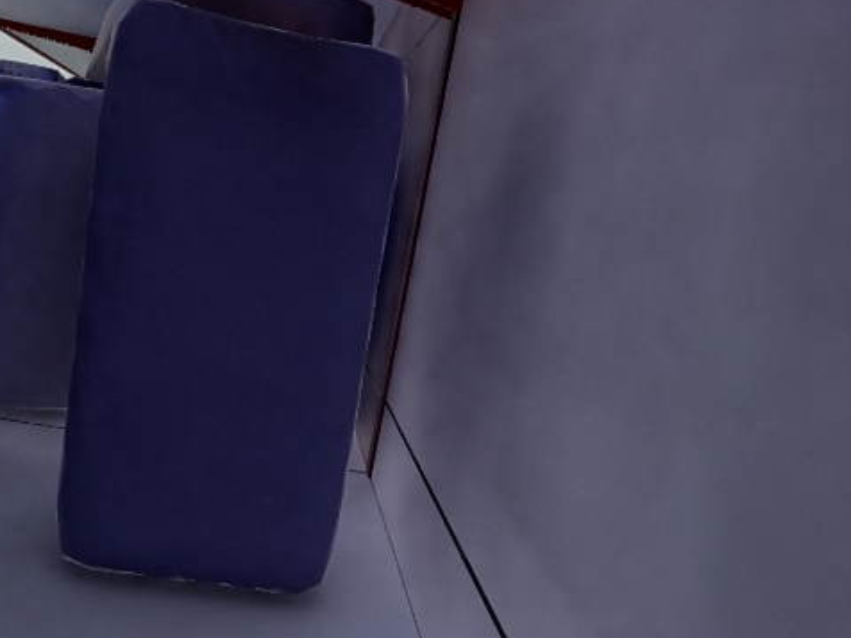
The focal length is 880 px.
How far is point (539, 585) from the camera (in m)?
0.183
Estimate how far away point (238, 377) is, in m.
0.267
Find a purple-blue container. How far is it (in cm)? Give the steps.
Position in the image: (261, 127)
Opposite edges: (176, 580), (267, 27)
Apparent size = sqrt((267 - 176)**2 + (580 - 27)**2) = 560 px
True size ~ 17.1 cm
Depth = focal length * true size / apparent size = 880 * 17.1 / 560 = 26.9 cm
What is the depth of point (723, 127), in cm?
13.6
